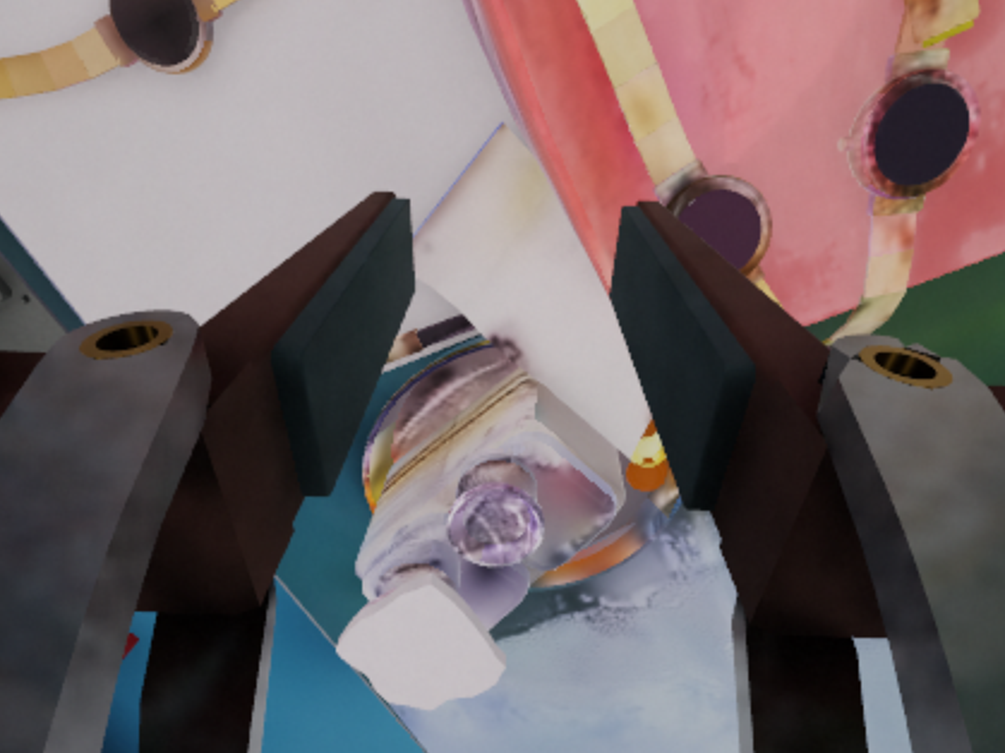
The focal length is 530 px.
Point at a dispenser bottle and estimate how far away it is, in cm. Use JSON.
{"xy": [464, 497], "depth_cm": 19.7}
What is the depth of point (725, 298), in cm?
6.2
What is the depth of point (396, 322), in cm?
9.3
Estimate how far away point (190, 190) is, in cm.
24.9
